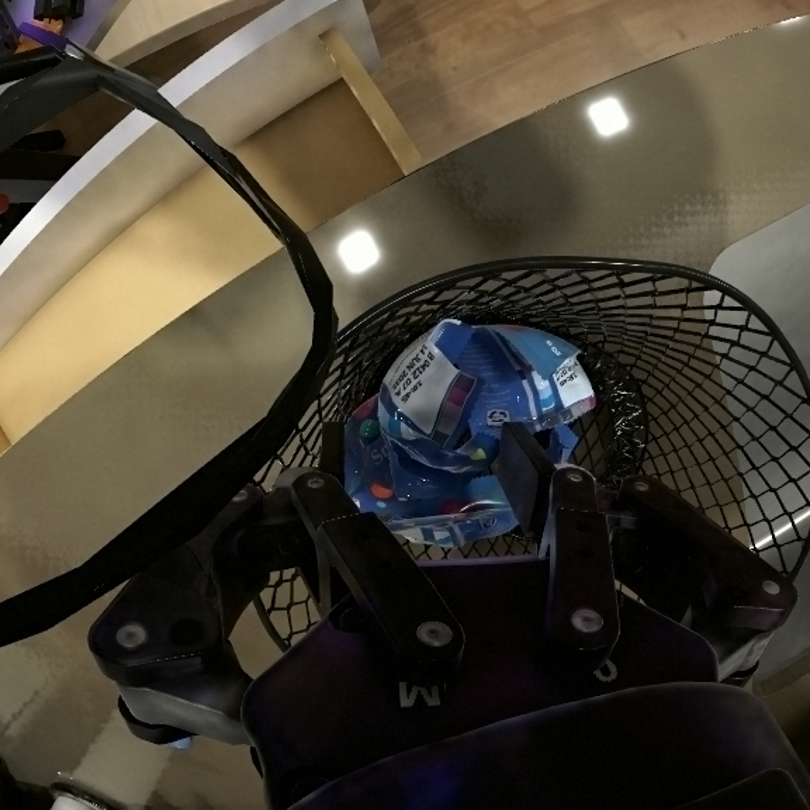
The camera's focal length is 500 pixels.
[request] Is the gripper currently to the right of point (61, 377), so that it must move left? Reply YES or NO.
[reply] YES
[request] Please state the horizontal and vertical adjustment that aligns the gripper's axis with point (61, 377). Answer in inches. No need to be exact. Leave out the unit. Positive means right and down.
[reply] (-13, 3)
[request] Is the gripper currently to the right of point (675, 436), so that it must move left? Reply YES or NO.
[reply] NO
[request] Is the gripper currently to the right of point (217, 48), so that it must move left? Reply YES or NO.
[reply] YES
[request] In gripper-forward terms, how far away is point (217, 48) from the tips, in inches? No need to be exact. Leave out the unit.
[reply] 6
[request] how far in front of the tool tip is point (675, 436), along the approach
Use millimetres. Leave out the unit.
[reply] 45
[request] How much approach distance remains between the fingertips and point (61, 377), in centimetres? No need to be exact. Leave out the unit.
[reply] 29
